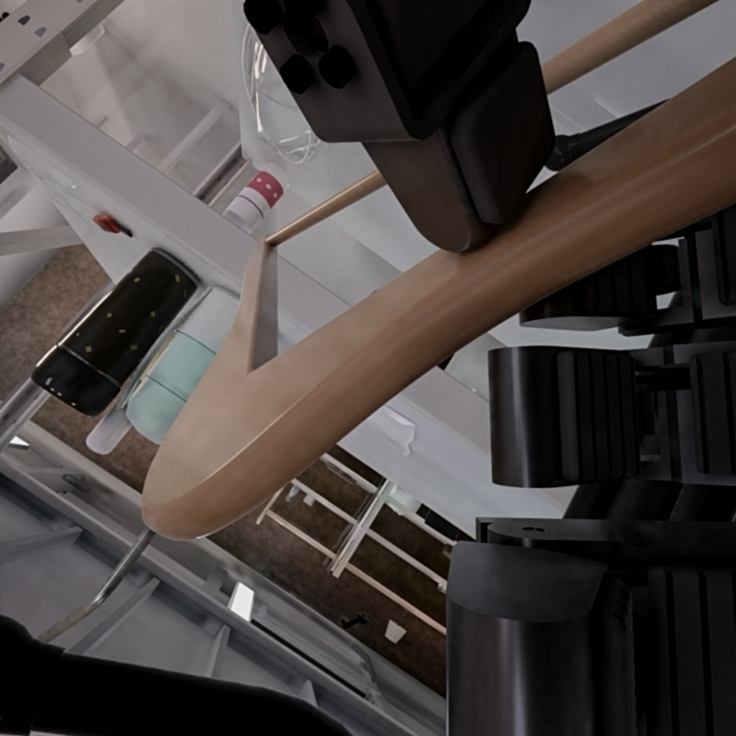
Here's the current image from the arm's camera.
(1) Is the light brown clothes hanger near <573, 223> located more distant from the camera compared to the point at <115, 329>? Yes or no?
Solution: No.
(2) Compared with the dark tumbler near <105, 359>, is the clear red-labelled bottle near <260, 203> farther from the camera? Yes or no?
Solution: Yes.
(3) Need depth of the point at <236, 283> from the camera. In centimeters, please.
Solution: 54.1 centimeters.
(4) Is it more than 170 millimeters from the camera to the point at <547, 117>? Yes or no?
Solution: No.
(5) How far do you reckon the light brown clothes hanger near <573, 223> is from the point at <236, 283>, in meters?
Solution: 0.504 meters.
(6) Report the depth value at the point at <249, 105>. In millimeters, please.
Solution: 1028 millimeters.
